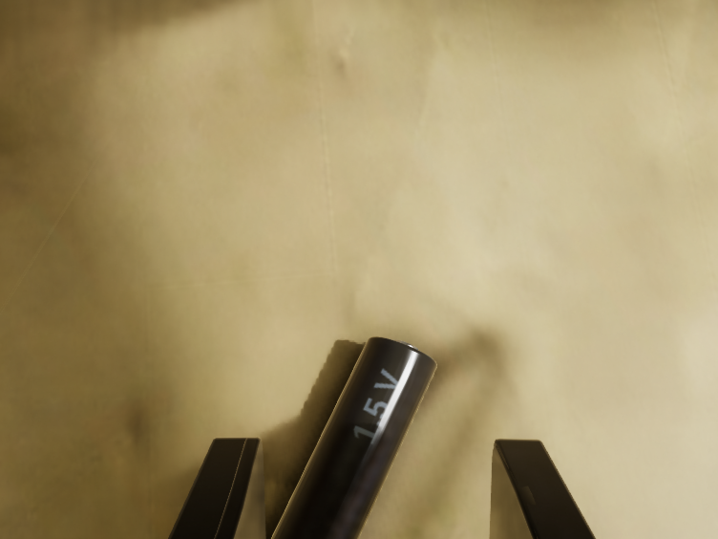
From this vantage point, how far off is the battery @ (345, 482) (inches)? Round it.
5 in
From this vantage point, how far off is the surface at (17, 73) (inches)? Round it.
7 in
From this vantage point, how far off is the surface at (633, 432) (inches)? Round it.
6 in
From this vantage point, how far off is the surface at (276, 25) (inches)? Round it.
7 in
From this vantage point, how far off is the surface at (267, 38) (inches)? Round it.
7 in
